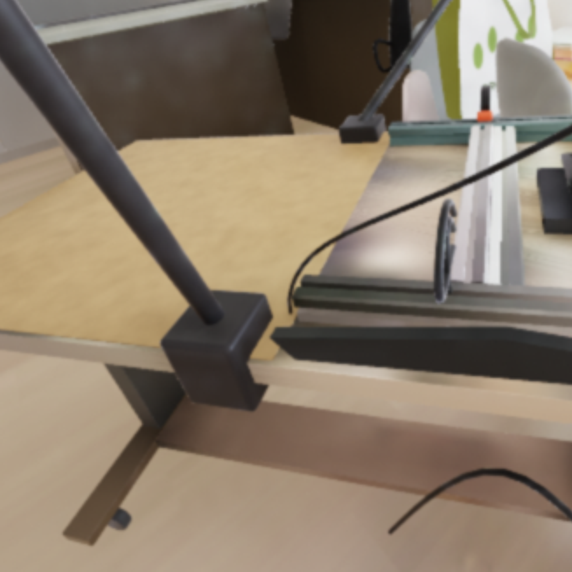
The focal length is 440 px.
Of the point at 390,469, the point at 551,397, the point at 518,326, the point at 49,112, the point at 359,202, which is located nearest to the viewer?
the point at 49,112

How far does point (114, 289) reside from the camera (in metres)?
0.63

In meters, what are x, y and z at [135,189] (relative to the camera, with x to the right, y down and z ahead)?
(-0.097, -0.070, 0.319)

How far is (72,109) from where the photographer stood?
0.855ft

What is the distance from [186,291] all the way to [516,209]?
38.0 cm

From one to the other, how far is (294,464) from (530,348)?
83.6 centimetres

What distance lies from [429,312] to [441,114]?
1.38 m

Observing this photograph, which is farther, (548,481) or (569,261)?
(548,481)

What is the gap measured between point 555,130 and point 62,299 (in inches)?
30.72

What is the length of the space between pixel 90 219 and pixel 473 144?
0.66 meters

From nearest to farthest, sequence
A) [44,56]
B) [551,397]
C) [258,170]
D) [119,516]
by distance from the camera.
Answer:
[44,56] < [551,397] < [258,170] < [119,516]

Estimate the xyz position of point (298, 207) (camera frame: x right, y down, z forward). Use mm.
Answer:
(27, -129, 685)

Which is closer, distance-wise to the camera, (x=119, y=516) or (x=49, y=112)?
(x=49, y=112)

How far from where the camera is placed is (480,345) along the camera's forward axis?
0.33m

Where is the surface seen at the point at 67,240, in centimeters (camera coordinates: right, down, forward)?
(-32.6, -8.5, 77.7)

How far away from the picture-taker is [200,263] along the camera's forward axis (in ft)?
2.06

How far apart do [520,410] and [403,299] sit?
0.449 feet

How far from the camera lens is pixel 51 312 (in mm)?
624

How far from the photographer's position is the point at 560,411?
1.128 feet

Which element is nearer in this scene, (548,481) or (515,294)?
(515,294)

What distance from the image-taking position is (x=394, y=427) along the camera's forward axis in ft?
3.45

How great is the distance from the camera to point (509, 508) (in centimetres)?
86.0

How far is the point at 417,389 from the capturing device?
15.52 inches
